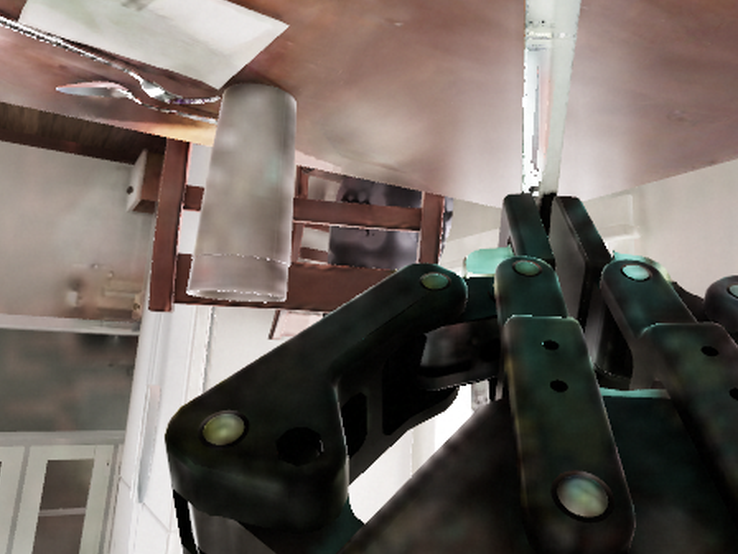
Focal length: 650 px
Input: Does a 20 centimeters opening suffice to grasp the tall grey cup at x=244, y=157 across its width? Return a boolean.
Output: True
Input: Give an estimate of the overall length of the tall grey cup at x=244, y=157. Round it.
Output: ~16 centimeters
Input: Which is farther from the spot the photo was taken from, the spoon or the white napkin at x=122, y=10?
Output: The spoon
